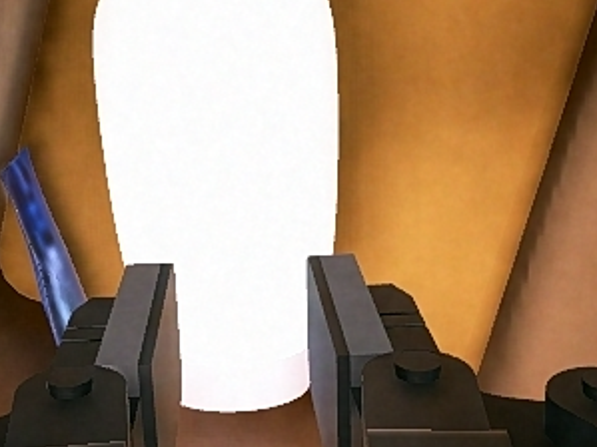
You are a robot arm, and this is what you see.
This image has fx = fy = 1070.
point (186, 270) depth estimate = 22.2 centimeters
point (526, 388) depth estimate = 25.4 centimeters
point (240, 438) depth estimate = 25.3 centimeters
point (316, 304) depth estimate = 14.4 centimeters
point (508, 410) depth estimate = 11.8 centimeters
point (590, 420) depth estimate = 10.6 centimeters
